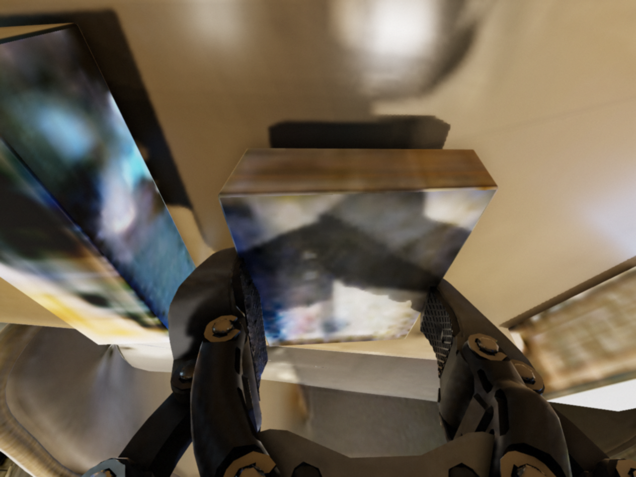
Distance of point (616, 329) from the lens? 14.9 cm
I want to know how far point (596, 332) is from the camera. 15.7 cm
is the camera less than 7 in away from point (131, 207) Yes
